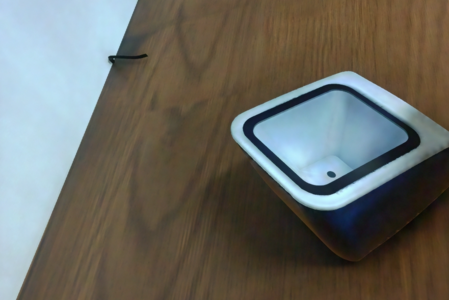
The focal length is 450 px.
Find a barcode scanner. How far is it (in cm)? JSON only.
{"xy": [326, 158], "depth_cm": 28.6}
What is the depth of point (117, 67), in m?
0.485
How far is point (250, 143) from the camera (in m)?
0.243
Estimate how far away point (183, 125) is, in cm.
40.1
